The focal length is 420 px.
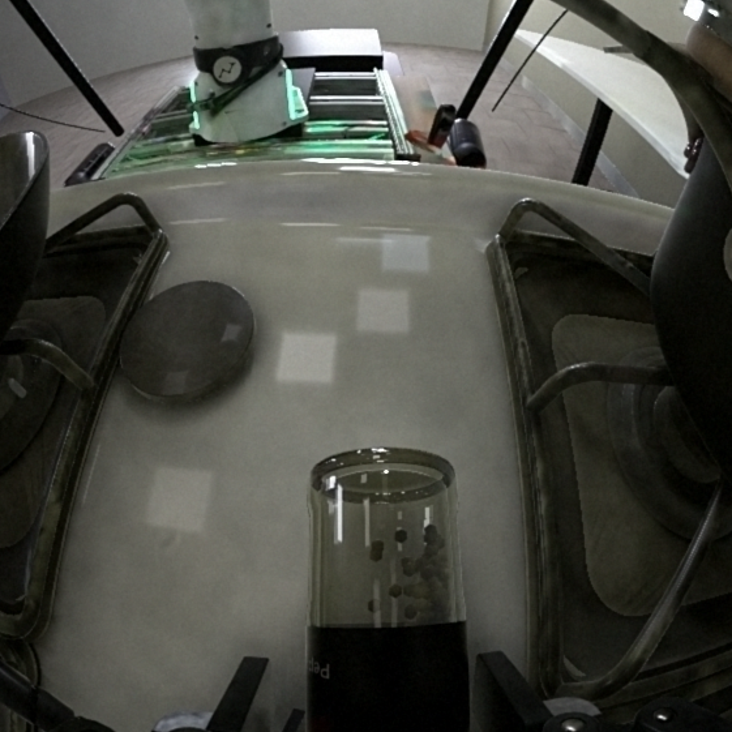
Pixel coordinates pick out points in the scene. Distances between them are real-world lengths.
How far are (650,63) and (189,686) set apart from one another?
218 millimetres

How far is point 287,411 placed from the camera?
0.16 metres

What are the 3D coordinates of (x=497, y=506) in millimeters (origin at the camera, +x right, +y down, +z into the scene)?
(46, 49, 138)

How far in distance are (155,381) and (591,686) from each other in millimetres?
182

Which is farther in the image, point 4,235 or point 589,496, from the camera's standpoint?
point 589,496

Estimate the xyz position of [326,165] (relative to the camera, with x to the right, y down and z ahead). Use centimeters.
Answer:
(-2.2, -11.7, 22.7)

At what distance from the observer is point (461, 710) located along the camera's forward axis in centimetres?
7.4

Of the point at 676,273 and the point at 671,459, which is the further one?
the point at 671,459

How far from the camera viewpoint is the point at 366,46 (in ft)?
3.07

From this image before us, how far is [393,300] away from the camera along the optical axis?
0.622 feet

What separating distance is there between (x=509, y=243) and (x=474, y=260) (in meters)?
0.03

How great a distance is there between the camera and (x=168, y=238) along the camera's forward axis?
216 mm

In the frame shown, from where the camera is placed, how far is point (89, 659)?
0.10 metres

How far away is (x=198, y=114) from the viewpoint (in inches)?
20.19

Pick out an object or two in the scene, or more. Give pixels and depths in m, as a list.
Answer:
- grate (641,650): 0.077 m
- round grey disc (215,320): 0.170 m

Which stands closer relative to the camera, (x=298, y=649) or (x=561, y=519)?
(x=298, y=649)

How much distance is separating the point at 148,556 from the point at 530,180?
0.27 metres

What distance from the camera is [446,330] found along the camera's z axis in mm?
181
